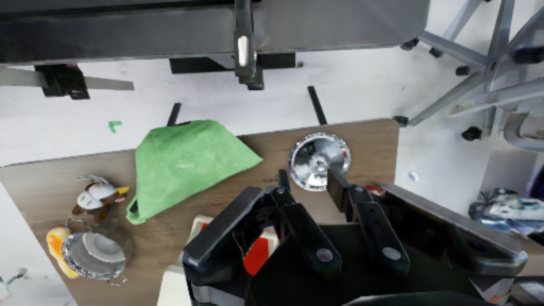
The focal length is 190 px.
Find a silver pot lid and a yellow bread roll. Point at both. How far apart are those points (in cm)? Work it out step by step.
Silver pot lid: pixel (330, 153), depth ≈ 29.2 cm
Yellow bread roll: pixel (56, 243), depth ≈ 31.1 cm
Offset across the image ≈ 47.1 cm
Depth offset = 31.1 - 29.2 = 1.9 cm
Distance = √(offset across the image² + depth offset²) = √(47.1² + 1.9²) = 47.1 cm
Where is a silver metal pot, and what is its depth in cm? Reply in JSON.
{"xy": [96, 256], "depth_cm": 34.5}
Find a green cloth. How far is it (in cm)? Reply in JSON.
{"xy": [176, 162], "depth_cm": 27.2}
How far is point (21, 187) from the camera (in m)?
0.302
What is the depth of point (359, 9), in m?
0.182
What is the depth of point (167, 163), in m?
0.269
